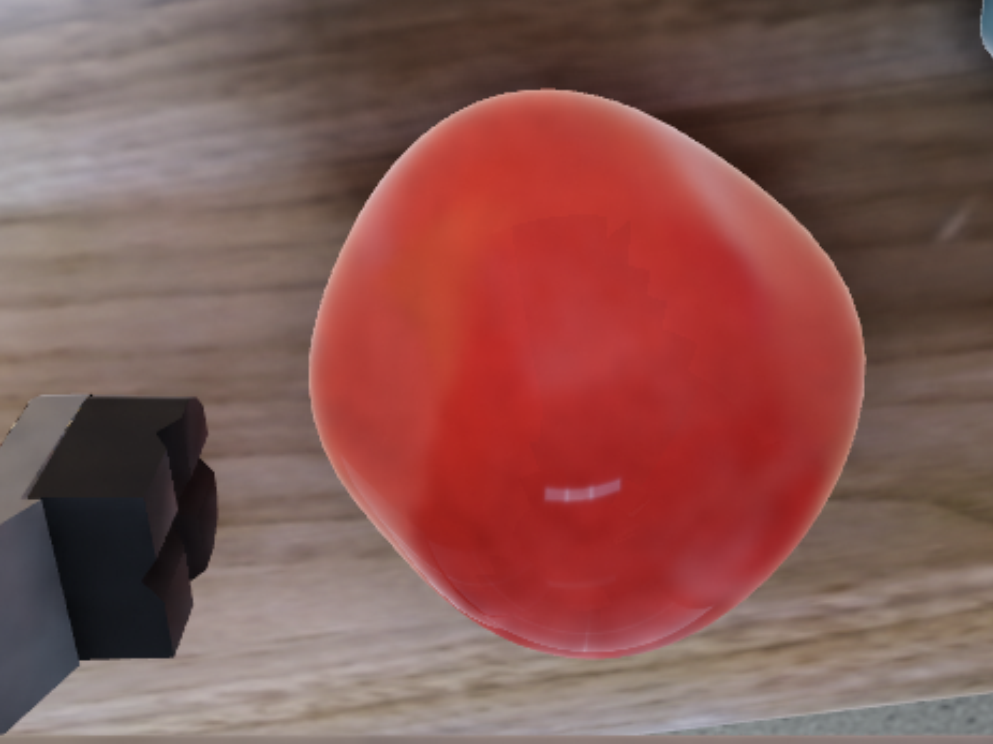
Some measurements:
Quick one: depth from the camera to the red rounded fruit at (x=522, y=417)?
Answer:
~107 millimetres
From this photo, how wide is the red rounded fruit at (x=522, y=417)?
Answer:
~55 millimetres
